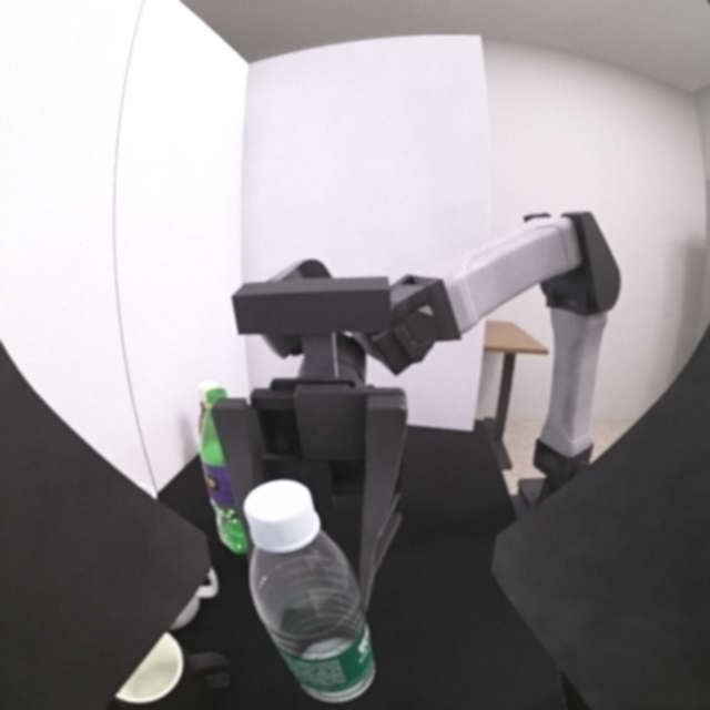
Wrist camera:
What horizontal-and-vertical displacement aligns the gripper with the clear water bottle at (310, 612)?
2.0 centimeters to the left / 6.8 centimeters down.
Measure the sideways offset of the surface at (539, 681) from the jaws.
19.2 centimeters to the right.
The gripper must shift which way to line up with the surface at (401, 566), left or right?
Right.
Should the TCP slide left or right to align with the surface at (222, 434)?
Left.
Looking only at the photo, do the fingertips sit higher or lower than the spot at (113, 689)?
Higher.
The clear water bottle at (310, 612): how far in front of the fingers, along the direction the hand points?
5.6 centimeters.
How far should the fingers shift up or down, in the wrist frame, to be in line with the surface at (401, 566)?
23.1 centimeters down.
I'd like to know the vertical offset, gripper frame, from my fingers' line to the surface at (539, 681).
28.7 centimeters down.
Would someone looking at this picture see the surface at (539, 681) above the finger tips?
No.
